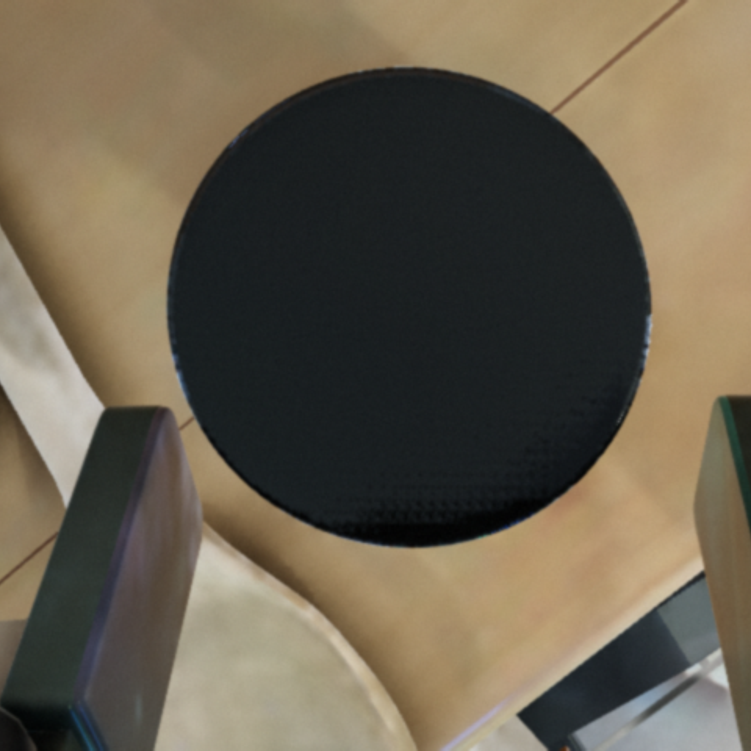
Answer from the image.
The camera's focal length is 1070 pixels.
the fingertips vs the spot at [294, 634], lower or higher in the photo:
Higher.
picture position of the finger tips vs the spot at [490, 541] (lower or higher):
Higher.
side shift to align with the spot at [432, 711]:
Left: 5 mm.
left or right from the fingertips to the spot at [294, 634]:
Left.
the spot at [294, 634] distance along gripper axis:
21 mm.
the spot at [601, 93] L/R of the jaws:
Right.
